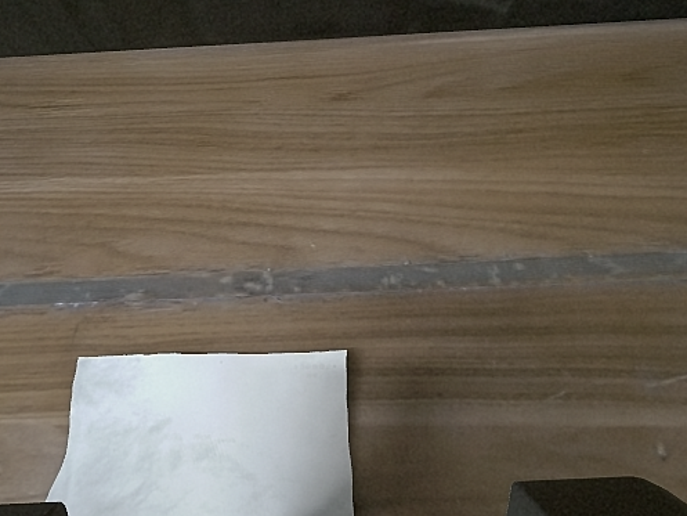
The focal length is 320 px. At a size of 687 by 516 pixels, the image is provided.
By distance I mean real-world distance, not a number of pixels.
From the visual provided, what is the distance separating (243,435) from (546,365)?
0.559 feet

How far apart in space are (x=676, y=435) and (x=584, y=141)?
0.202 meters

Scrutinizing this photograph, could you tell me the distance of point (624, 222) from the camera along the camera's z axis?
0.235 meters

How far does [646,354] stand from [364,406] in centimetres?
16.0

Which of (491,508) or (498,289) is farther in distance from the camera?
(498,289)

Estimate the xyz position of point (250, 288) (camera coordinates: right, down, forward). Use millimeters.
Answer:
(-61, 21, 204)

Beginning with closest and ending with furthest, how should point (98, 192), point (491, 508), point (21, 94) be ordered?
point (491, 508), point (98, 192), point (21, 94)

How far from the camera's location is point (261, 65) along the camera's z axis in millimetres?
312

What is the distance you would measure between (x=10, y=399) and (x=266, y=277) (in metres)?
0.163

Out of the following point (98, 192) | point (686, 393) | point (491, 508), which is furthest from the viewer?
point (98, 192)

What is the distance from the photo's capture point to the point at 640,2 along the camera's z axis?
35.9 centimetres

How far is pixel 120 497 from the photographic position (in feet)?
0.466

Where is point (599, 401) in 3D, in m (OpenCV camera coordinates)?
(0.134, 0.077, 0.180)

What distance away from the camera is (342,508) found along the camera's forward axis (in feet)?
0.481

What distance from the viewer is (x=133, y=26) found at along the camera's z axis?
0.311 m

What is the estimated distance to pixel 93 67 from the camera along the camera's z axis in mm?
310

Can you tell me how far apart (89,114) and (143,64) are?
0.076m

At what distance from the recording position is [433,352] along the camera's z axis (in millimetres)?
189

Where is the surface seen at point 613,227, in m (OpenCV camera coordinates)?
(0.176, -0.018, 0.233)

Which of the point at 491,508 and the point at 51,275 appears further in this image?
the point at 51,275

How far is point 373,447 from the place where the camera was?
0.164 m

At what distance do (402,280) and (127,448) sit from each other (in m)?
0.181

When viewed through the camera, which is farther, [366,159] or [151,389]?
[366,159]
